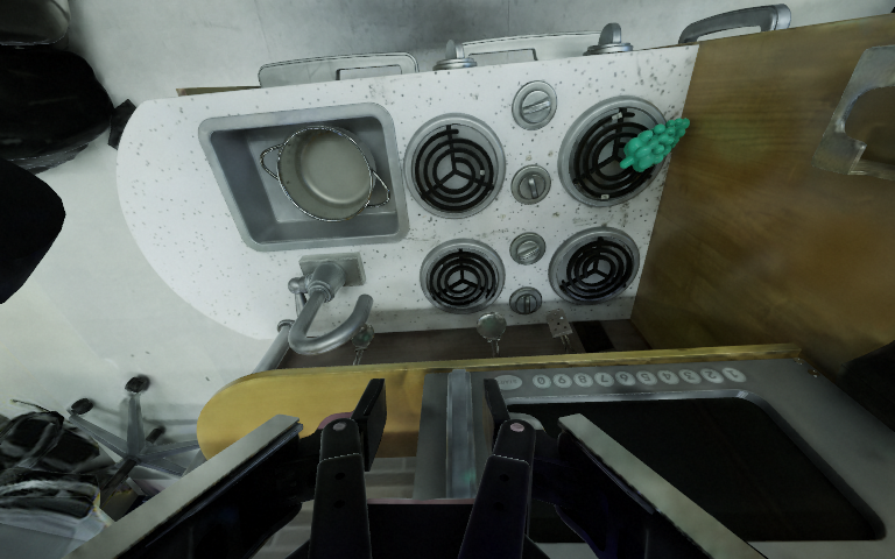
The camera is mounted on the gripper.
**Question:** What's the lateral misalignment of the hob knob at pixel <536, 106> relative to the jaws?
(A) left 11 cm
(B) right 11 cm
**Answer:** B

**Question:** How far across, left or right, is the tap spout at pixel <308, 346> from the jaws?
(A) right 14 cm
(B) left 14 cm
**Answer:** B

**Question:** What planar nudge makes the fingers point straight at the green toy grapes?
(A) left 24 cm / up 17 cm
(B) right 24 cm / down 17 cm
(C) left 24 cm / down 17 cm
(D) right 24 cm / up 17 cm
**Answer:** D

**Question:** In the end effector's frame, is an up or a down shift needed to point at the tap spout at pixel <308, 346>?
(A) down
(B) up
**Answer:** A

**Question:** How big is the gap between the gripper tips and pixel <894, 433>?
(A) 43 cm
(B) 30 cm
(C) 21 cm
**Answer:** B

